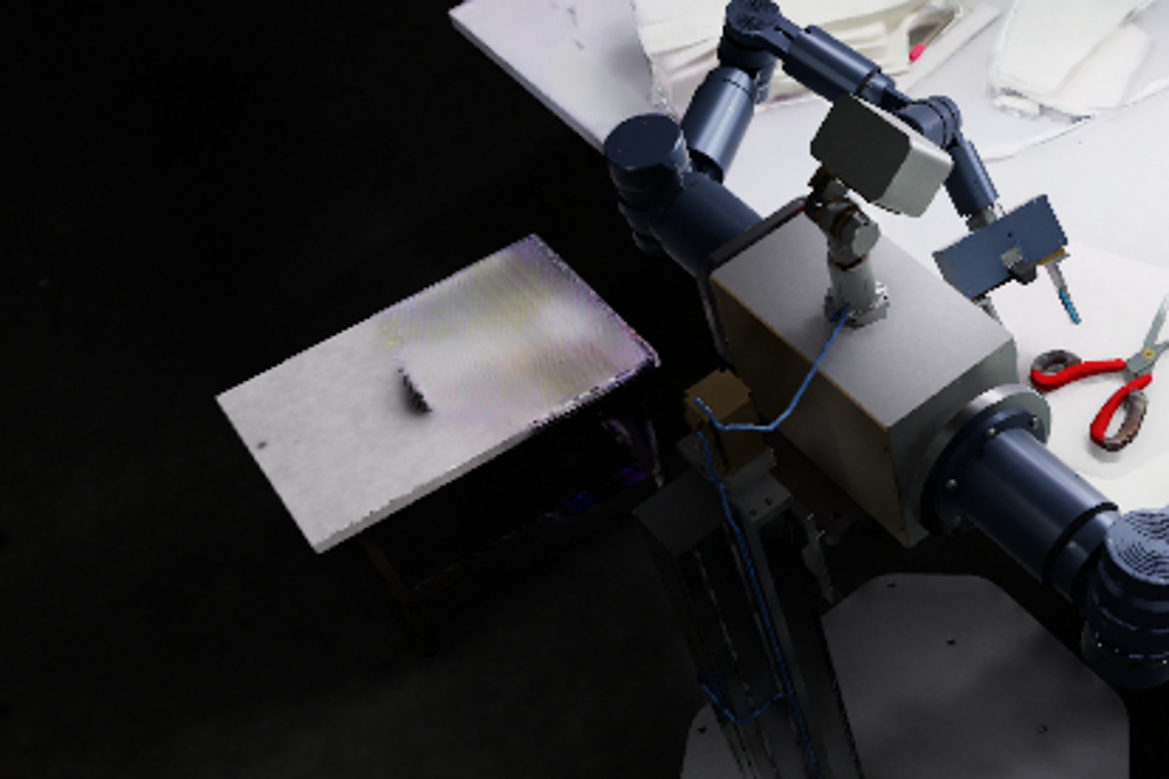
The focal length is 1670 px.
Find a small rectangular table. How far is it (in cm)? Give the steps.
Pixel: (439, 354)
Opposite edges: (308, 539), (615, 313)
Size in the image = √((615 - 308)² + (539 - 313)²) = 381 px
Real size ≈ 64.4 cm
Depth = focal length × real size / size in the image = 1670 × 64.4 / 381 = 282.3 cm
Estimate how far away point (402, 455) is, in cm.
279.5
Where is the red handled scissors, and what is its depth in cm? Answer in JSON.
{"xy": [1048, 365], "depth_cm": 219.5}
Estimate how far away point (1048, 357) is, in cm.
219.0
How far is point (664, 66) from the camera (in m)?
2.56
